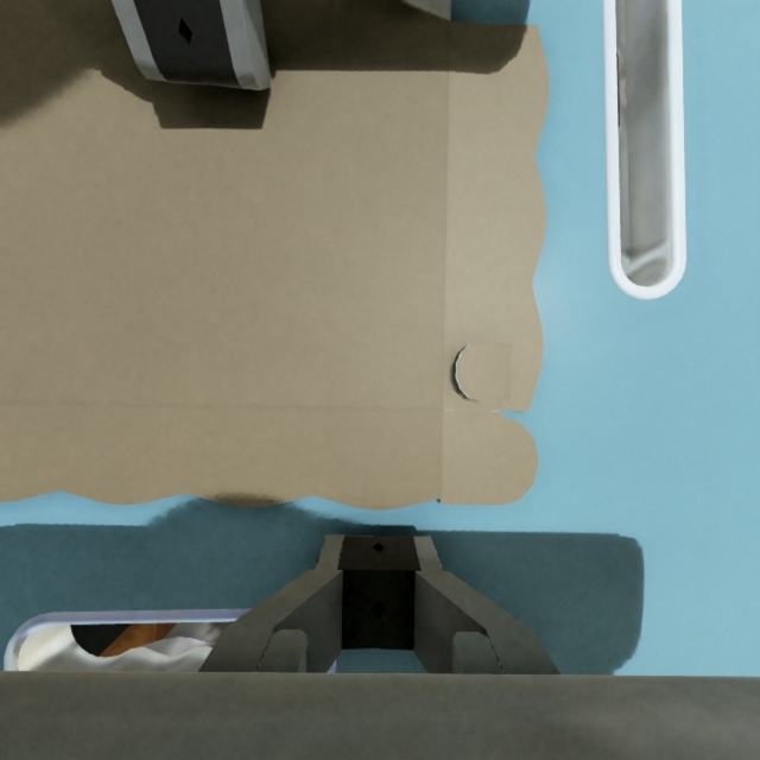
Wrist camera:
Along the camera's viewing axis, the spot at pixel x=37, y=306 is 9 cm out.
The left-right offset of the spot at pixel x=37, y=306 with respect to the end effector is 10 cm to the left.
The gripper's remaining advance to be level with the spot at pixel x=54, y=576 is 1 cm.
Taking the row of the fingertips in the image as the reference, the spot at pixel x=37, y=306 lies above it.
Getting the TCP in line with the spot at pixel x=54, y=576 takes 10 cm to the left and 1 cm down.
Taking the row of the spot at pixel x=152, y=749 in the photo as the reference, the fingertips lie above it.
